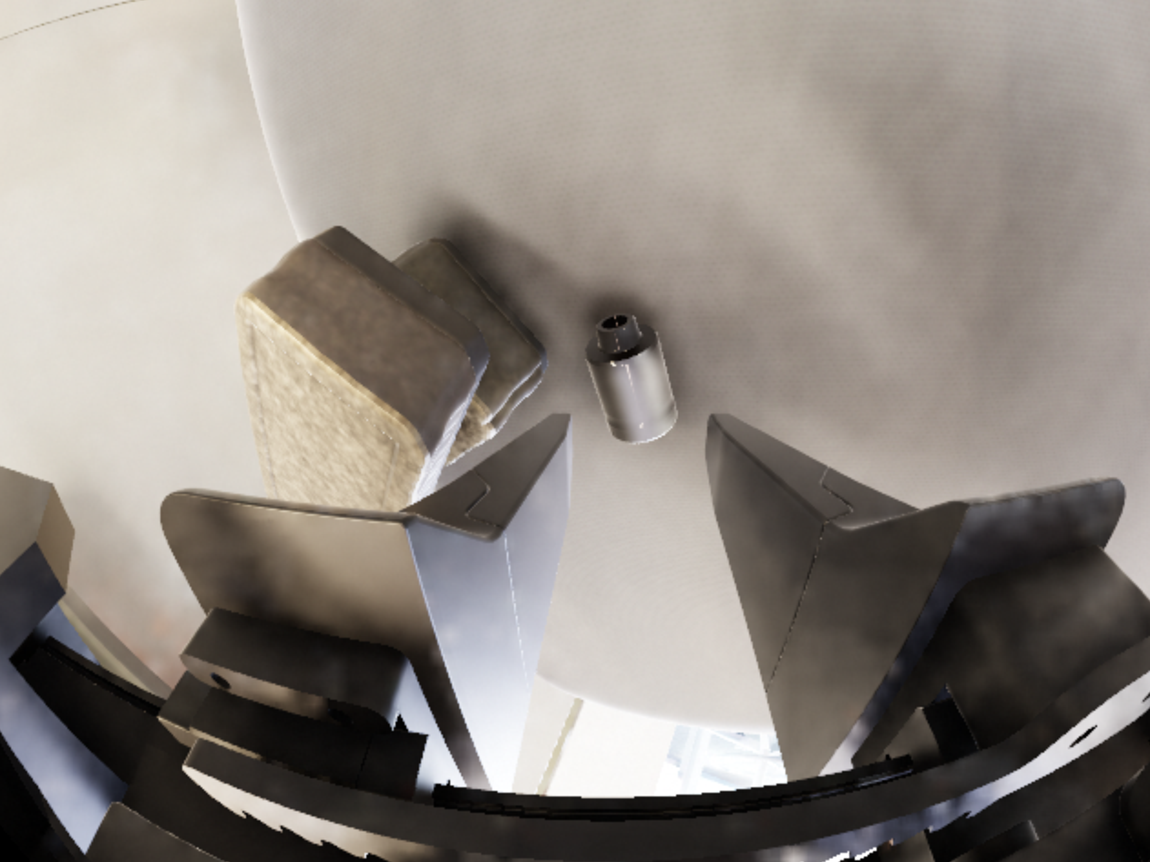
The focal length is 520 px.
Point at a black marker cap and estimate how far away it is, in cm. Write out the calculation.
Position in the image: (635, 392)
Edge pixels: (611, 315), (652, 440)
Size in the image = √((652 - 611)² + (440 - 315)²) = 132 px
Actual size ≈ 3.2 cm
Depth = focal length × actual size / size in the image = 520 × 3.2 / 132 = 12.6 cm
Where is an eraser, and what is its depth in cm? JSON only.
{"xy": [338, 352], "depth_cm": 8.1}
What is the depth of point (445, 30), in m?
0.098
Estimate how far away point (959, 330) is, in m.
0.101
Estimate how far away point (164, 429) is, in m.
0.259
